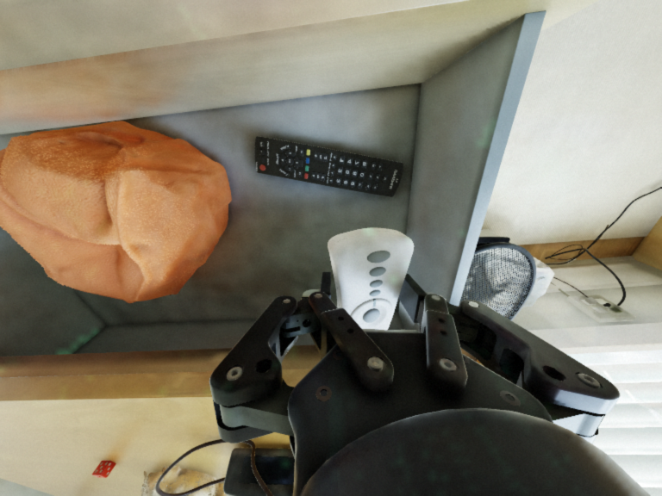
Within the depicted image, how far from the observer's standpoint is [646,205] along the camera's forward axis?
0.824 metres

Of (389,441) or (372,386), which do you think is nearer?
(389,441)

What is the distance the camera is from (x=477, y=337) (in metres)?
0.118

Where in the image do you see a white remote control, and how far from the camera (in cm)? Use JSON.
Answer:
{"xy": [364, 276], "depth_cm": 13.6}

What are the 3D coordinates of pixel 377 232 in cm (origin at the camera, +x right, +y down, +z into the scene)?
(3.2, -1.0, 13.5)

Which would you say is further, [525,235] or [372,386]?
[525,235]

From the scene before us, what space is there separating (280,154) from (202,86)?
0.109 metres

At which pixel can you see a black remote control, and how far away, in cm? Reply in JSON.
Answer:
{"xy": [290, 164], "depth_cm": 27.7}

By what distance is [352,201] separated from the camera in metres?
0.324

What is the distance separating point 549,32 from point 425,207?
85.1 cm

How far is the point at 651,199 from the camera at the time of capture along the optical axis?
0.812m

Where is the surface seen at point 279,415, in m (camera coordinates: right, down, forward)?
(-0.017, 0.054, 0.063)

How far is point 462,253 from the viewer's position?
0.616ft

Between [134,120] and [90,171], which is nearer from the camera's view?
[90,171]

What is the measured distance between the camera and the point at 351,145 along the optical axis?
0.932 ft

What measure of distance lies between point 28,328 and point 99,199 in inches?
17.81

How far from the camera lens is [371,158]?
0.268 meters

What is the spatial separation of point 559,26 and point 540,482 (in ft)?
3.575

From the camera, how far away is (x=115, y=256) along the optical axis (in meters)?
0.244
